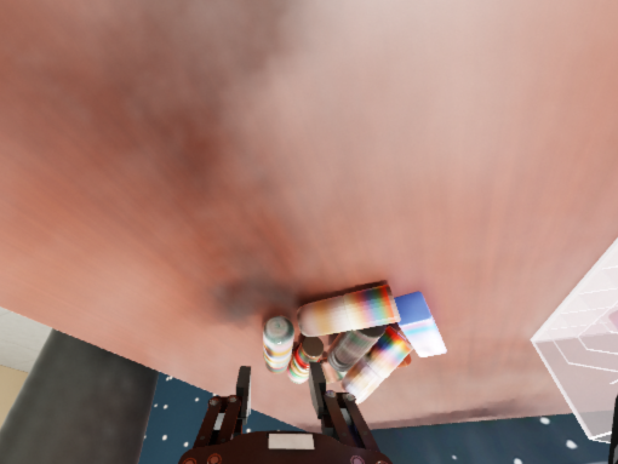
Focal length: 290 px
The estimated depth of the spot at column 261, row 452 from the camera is 12.1 cm.
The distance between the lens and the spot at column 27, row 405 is 21.5 cm.
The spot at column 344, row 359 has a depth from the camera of 22.0 cm.
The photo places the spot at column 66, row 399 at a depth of 22.2 cm.
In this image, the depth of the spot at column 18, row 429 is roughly 20.3 cm.
